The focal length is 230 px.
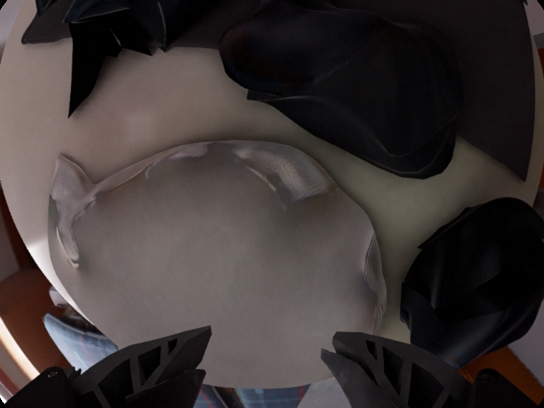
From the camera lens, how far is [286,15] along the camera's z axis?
10.7cm

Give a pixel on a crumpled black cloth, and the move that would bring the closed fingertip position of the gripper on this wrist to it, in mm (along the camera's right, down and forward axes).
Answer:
(86, 62), offset (-143, -171, 29)

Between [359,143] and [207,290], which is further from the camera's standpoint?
[207,290]

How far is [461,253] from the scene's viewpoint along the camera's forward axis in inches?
4.65

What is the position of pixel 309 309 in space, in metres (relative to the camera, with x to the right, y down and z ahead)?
(0.029, 0.082, 0.164)

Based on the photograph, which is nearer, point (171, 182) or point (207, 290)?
point (171, 182)

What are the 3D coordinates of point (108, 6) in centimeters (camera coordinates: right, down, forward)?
(-7.7, -9.3, 6.0)

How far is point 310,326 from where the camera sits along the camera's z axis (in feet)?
0.544

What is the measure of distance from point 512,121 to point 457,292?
20.3 centimetres

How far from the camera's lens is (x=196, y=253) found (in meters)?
0.150

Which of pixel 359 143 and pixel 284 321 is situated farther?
pixel 284 321

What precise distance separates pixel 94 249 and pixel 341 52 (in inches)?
9.01

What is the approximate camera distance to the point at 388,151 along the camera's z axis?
0.123m

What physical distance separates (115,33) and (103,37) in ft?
0.041

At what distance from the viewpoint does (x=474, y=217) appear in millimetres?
122

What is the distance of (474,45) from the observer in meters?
0.122

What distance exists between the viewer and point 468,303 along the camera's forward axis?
11.2 centimetres

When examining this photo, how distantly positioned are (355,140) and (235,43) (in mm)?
101
